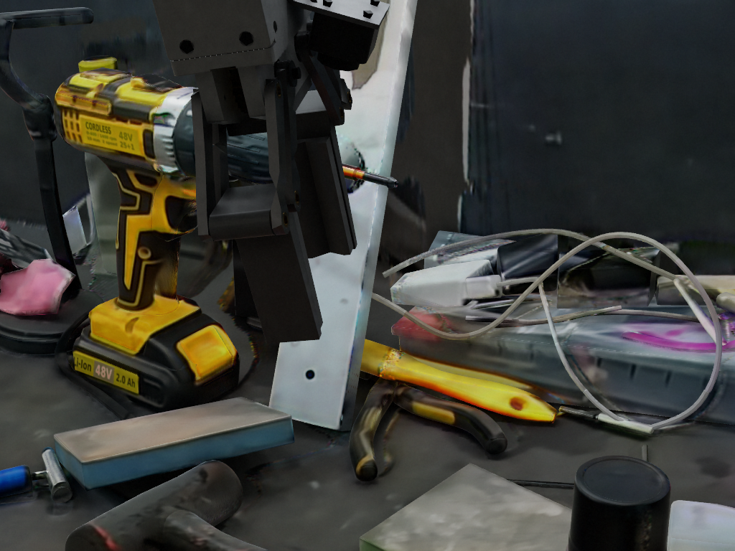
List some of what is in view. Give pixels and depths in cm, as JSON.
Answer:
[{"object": "white charger", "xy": [445, 287], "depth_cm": 87.9}, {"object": "yellow cordless drill", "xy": [141, 341], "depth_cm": 83.0}, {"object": "yellow handled pliers", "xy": [390, 389], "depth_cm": 82.3}, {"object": "sanding block", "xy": [105, 458], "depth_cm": 69.7}]

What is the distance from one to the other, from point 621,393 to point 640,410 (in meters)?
0.017

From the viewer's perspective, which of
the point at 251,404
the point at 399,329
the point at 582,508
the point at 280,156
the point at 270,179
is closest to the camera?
the point at 280,156

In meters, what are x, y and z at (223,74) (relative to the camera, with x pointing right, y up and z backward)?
(-0.054, 0.076, -0.482)

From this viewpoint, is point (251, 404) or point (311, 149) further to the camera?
point (251, 404)

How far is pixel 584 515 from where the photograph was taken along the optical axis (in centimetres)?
54.0

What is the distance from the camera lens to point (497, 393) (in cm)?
82.2

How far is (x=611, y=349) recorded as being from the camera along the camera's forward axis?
31.98 inches

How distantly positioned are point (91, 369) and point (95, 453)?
0.516ft

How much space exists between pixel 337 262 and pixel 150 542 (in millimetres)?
224

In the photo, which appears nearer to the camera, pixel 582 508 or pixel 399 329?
pixel 582 508

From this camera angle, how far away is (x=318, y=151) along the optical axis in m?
0.561

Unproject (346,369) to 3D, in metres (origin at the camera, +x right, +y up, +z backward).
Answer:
(-0.013, -0.058, -0.790)

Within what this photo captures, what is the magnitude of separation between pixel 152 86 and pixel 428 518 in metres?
0.304

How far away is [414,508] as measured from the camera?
2.312ft

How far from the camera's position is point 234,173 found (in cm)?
74.1

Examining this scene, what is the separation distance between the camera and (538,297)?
2.902 feet

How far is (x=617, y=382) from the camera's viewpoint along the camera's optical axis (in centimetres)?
81.9
